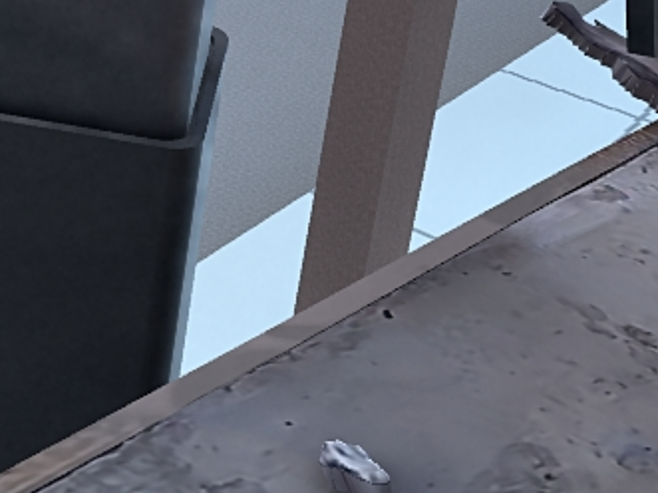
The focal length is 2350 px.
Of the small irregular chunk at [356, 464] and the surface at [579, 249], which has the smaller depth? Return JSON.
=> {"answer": "small irregular chunk at [356, 464]"}
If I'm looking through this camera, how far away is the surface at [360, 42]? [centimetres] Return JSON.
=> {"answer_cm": 208}
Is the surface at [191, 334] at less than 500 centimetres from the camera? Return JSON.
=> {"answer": true}
